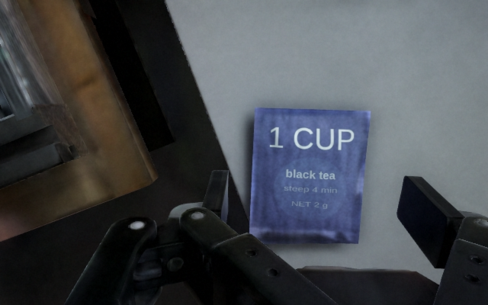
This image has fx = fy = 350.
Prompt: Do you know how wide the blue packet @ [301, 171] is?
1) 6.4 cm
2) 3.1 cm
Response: 1

